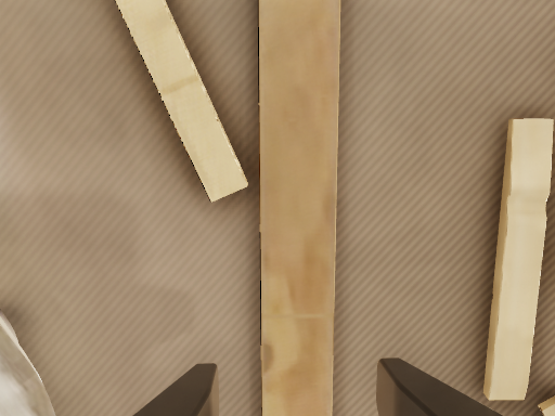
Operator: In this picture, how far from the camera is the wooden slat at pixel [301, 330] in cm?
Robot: In camera coordinates, the wooden slat at pixel [301, 330] has a depth of 14.1 cm.
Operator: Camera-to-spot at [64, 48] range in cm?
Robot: Seen from the camera, the spot at [64, 48] lies at a depth of 12.8 cm.
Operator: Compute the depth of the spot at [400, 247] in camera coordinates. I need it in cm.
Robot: Seen from the camera, the spot at [400, 247] lies at a depth of 14.0 cm.
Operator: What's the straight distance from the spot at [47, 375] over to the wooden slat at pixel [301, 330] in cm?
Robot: A straight line from the spot at [47, 375] to the wooden slat at pixel [301, 330] would be 6.9 cm long.
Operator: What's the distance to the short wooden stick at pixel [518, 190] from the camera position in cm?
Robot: The depth of the short wooden stick at pixel [518, 190] is 13.2 cm.
